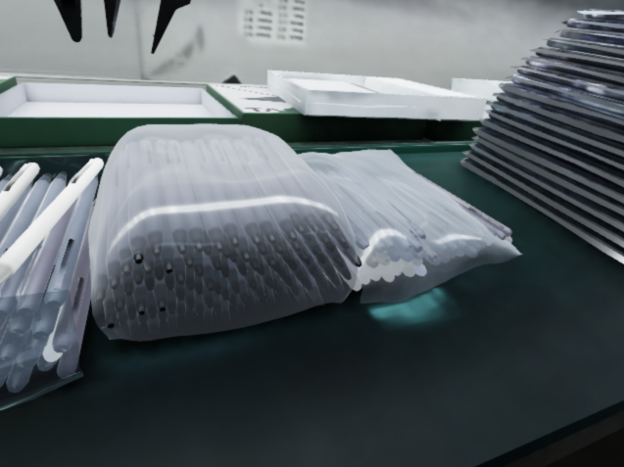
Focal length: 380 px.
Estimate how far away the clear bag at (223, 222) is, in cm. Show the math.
True size ≈ 12.7 cm
Opposite edges: (88, 240), (342, 208)
Size in pixels = √((342 - 88)² + (240 - 208)²) = 256 px
Distance from the camera = focal length × true size / size in pixels = 380 × 12.7 / 256 = 18.9 cm
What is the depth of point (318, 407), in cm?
16.8
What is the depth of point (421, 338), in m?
0.210
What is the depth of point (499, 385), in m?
0.190
